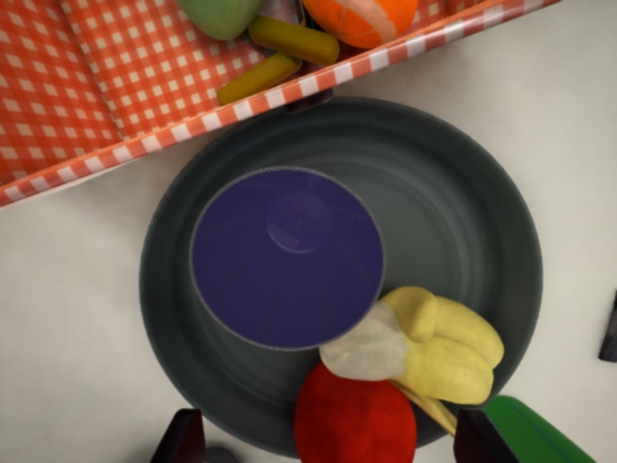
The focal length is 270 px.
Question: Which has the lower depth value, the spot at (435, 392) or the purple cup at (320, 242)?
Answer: the spot at (435, 392)

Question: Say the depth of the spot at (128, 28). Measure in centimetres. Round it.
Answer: 16 centimetres

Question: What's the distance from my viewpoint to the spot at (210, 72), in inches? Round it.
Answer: 6 inches

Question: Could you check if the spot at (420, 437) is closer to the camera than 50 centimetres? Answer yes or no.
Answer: yes

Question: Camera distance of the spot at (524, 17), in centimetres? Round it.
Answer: 16 centimetres

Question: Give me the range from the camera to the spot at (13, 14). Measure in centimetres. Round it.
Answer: 13 centimetres

